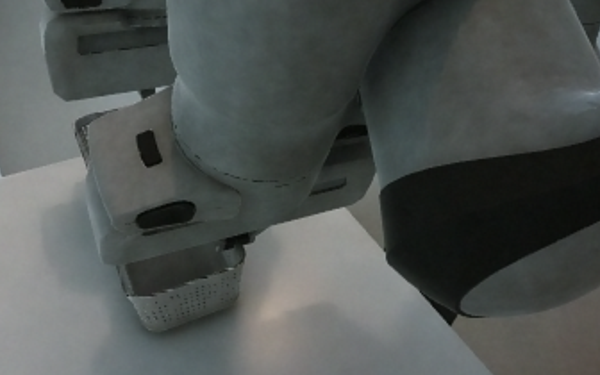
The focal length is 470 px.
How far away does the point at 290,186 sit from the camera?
0.817 feet

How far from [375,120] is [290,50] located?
0.05 m

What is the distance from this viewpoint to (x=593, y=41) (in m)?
0.58

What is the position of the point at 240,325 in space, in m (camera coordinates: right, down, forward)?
(-0.052, 0.121, 0.397)

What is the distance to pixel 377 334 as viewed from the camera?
403 mm

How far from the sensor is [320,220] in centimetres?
50.0

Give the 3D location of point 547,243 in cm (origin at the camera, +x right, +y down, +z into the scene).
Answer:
(7.7, 1.8, 14.6)

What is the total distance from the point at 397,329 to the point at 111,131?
0.29m

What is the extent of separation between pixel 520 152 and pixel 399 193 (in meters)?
0.04

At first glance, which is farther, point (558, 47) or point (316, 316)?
point (316, 316)

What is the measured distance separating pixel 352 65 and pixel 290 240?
1.008ft

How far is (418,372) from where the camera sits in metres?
0.38

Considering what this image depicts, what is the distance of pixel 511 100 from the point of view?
15.9 centimetres

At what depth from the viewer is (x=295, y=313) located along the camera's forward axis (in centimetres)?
41.2

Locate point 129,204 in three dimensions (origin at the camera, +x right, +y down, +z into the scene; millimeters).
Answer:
(-86, 9, 238)

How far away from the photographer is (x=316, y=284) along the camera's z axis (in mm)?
437

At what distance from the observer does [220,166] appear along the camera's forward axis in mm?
231

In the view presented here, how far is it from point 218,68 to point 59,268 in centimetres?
33.2

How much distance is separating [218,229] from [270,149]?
4.82 inches
